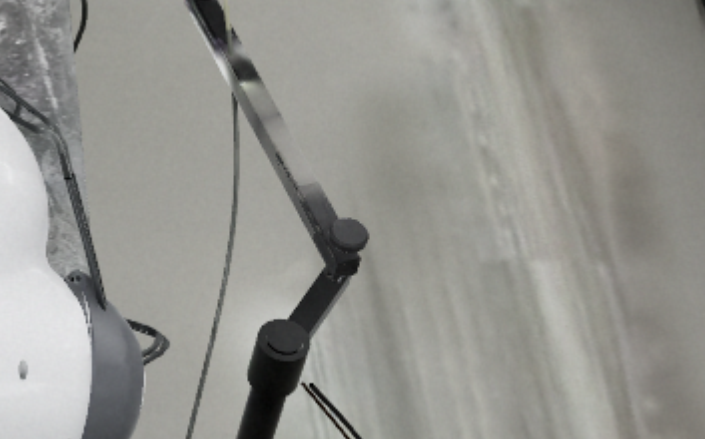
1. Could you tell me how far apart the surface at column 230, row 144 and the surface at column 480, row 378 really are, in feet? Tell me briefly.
That's roughly 2.1 ft.
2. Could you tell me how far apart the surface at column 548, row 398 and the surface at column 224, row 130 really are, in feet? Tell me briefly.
That's roughly 2.5 ft.
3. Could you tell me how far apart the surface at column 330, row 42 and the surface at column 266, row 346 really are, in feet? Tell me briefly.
That's roughly 7.5 ft.
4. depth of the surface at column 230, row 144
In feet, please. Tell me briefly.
Maybe 11.1 ft.
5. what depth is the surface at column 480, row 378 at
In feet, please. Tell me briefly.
10.3 ft from the camera.
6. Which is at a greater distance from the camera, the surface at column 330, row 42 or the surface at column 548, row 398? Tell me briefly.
The surface at column 330, row 42 is further away.
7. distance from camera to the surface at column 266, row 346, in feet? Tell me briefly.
Estimated at 4.5 ft.
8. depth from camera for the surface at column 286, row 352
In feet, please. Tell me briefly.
It's about 4.5 ft away.
